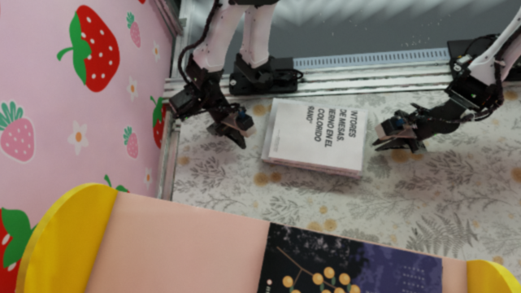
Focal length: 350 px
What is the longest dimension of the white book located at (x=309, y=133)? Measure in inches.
8.6 in.

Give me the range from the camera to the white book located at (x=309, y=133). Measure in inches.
34.8 in.

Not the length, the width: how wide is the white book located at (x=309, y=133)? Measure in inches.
6.1 in.

